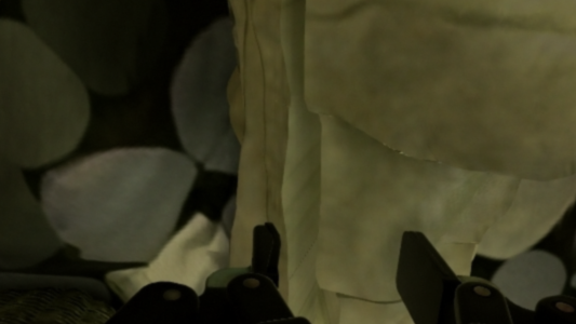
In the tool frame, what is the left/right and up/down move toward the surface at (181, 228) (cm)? Left by 8.4 cm; down by 7.1 cm.
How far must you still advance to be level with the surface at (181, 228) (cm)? 19.2 cm.
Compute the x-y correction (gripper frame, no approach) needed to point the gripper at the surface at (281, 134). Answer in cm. Left by 1.7 cm; up by 3.5 cm.
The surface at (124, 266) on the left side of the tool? Yes.
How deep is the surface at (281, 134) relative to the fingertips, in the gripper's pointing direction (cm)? 2.8 cm.
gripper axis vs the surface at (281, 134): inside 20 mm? No.
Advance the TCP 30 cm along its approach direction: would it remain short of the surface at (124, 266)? No.
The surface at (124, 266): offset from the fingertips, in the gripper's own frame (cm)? Left by 13.2 cm; down by 10.9 cm; forward by 20.8 cm.
